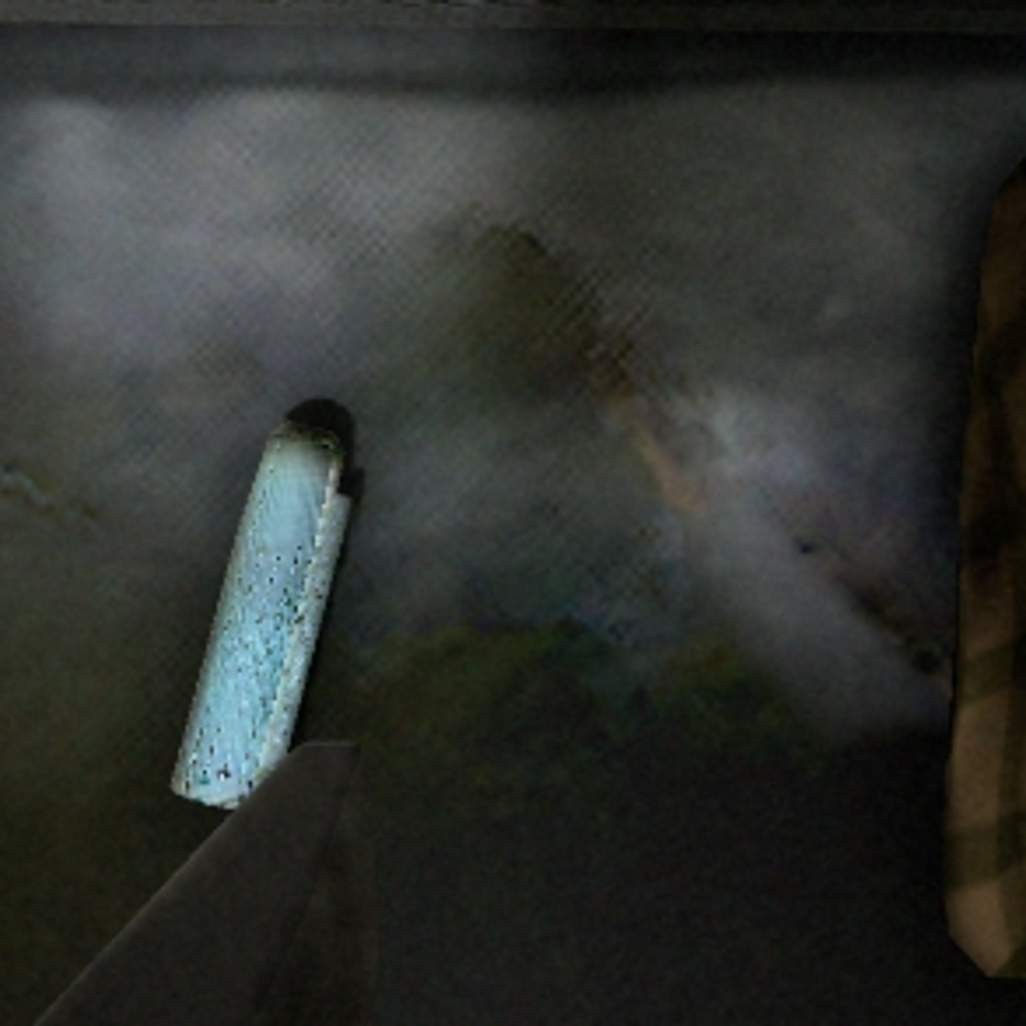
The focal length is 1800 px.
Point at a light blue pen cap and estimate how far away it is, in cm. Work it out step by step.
Pixel: (250, 642)
Endpoints: (219, 804), (318, 427)
Size in the image = √((318 − 219)² + (804 − 427)²) = 390 px
Real size ≈ 4.9 cm
Distance from the camera = focal length × real size ÷ size in the image = 1800 × 4.9 ÷ 390 = 22.6 cm
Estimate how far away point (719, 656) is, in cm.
23.9
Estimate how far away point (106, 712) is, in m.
0.240
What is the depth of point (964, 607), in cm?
23.0
